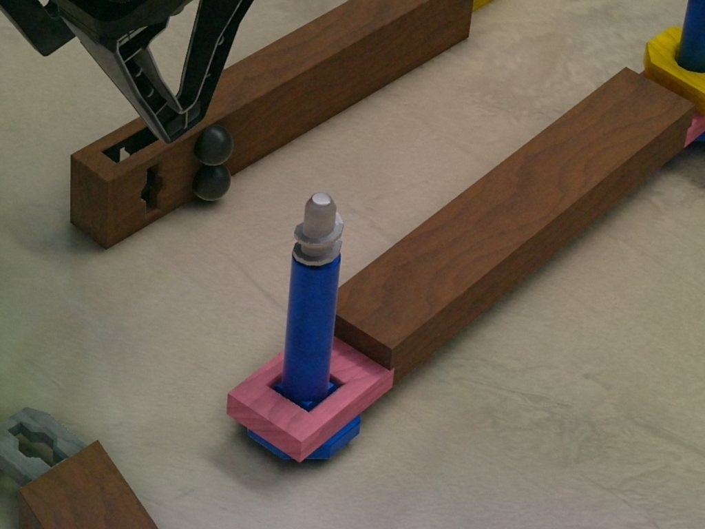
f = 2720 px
Q: Which lies at a shorter distance from the camera: the spot at column 398, row 461 or the spot at column 411, row 34?
A: spot at column 398, row 461
Q: depth from camera for the rail at pixel column 412, row 295
Answer in mm. Digits only.
A: 743
Q: Compute the depth of the bolt at pixel column 298, row 380 in camera coordinates. Answer in mm. Digits only.
A: 717
Q: Less than 500 millimeters from the camera: is that where the spot at column 425, row 368 is? Reply YES or NO.
A: NO
Q: What depth does the camera see the spot at column 197, row 63 at in mm? Digits only.
A: 726
